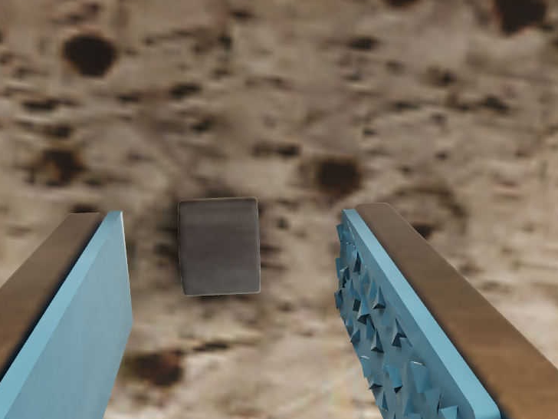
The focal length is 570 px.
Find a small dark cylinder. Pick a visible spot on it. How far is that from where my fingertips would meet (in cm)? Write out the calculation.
Where the fingertips would meet: pixel (231, 264), depth ≈ 9.4 cm
Small dark cylinder: pixel (215, 255), depth ≈ 11.3 cm
Forward = object depth - fingertip depth = 11.3 - 9.4 = 1.9 cm
Right of the fingertips ≈ -0.4 cm
Down from the fingertips ≈ 0.0 cm
Distance = sqrt(forward^2 + right^2 + down^2) = sqrt(1.9^2 + (-0.4)^2 + 0.0^2) = 1.9 cm
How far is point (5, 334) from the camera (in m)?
0.054
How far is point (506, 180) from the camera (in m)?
0.124
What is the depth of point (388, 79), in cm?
11.9
